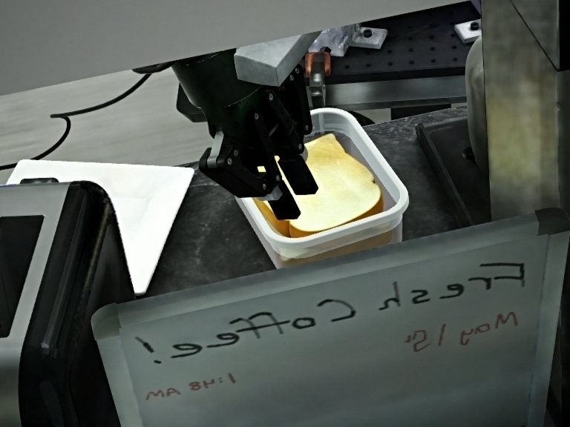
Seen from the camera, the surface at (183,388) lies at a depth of 98.3 centimeters.
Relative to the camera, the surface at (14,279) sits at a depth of 129.4 centimeters.
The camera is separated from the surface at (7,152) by 317.1 centimeters.
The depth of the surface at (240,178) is 126.1 centimeters.
